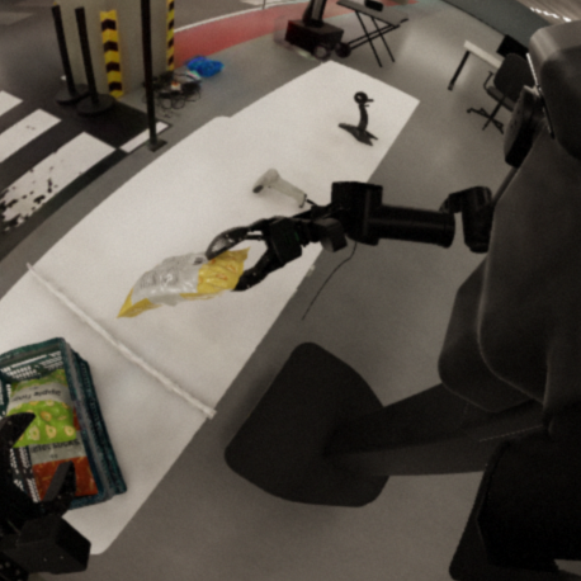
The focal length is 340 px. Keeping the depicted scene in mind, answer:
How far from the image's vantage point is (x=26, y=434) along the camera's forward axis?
39.9cm

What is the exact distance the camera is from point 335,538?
1.20 m

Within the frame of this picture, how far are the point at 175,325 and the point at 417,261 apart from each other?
1718 mm

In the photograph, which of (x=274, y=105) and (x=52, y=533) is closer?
(x=52, y=533)

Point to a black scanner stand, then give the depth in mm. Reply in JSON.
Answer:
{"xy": [363, 122], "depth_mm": 1314}

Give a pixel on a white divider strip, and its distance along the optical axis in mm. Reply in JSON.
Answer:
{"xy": [170, 385], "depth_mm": 633}

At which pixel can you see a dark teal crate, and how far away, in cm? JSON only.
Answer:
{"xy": [113, 486], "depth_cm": 48.1}

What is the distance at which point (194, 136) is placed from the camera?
3.482ft

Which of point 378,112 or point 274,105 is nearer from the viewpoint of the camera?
point 274,105

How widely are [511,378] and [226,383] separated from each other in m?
0.58

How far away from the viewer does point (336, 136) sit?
1.31 m

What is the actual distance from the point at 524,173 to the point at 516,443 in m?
0.27

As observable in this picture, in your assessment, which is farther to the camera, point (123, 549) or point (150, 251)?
point (123, 549)

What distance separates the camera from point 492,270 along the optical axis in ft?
0.98

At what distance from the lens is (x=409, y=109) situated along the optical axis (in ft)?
5.35

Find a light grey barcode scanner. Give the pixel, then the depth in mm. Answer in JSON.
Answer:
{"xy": [280, 187], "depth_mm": 949}

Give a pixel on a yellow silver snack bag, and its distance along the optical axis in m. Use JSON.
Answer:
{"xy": [182, 286], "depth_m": 0.509}

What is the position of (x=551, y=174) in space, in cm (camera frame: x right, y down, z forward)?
(23.1, -9.7, 22.4)

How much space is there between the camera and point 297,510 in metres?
1.24

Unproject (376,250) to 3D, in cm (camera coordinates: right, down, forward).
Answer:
(52.3, -23.9, 201.1)

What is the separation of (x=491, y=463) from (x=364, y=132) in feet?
4.63

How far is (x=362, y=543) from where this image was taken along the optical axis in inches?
47.65
